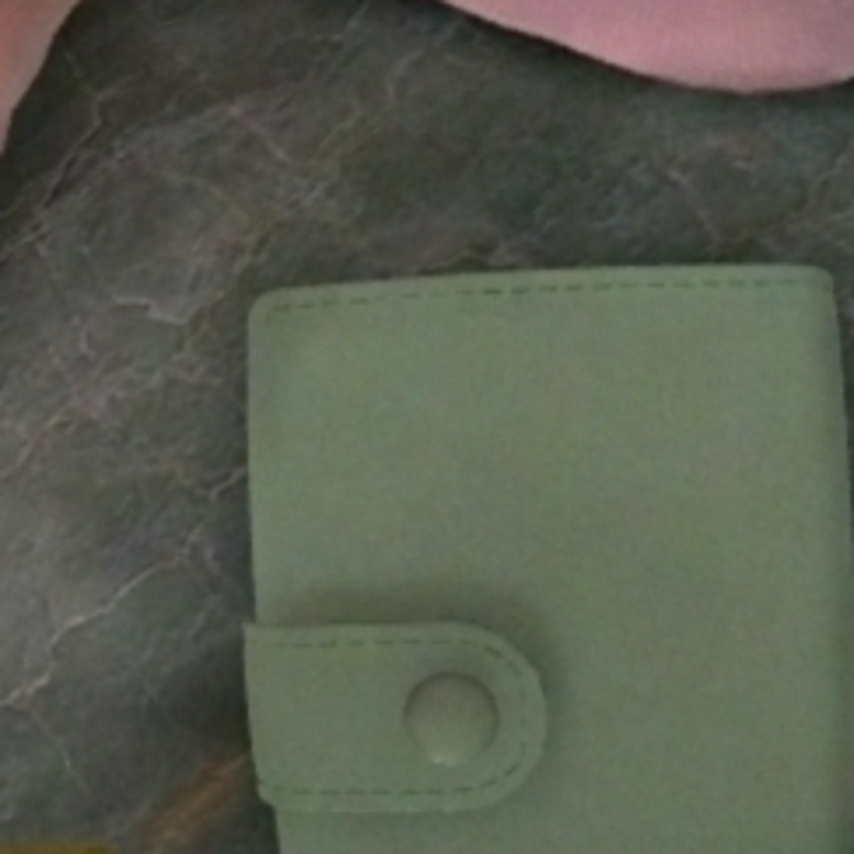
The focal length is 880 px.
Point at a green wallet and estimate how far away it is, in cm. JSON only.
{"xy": [488, 834], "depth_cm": 9.9}
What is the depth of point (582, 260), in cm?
11.5
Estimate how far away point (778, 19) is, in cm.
11.3
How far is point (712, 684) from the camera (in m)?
0.100
